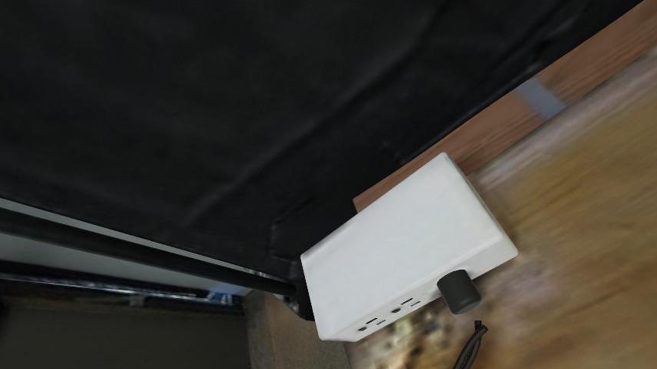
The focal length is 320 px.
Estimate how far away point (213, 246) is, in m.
0.40
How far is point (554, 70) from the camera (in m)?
0.28
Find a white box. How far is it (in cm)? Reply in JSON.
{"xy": [350, 272], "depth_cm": 22.2}
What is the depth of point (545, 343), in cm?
18.2
